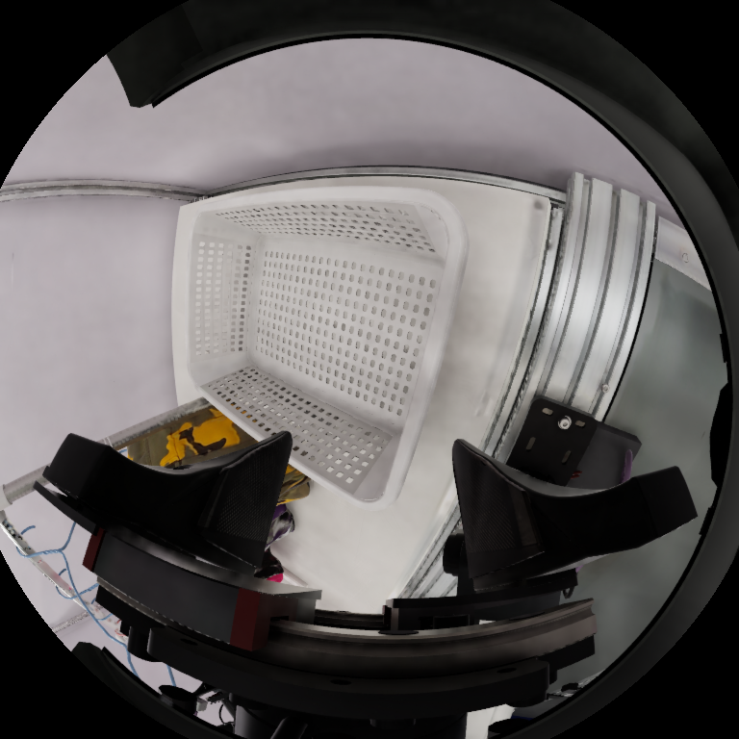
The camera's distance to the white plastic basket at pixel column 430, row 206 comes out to 5.8 inches.
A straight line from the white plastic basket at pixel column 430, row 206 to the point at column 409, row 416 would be 5.4 inches long.
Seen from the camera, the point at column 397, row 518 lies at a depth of 14.1 inches.
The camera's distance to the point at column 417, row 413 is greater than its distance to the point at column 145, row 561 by 6.4 inches.
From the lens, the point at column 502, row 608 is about 4.5 inches away.
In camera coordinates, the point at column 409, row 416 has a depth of 7.4 inches.
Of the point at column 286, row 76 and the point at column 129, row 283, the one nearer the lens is the point at column 286, row 76.
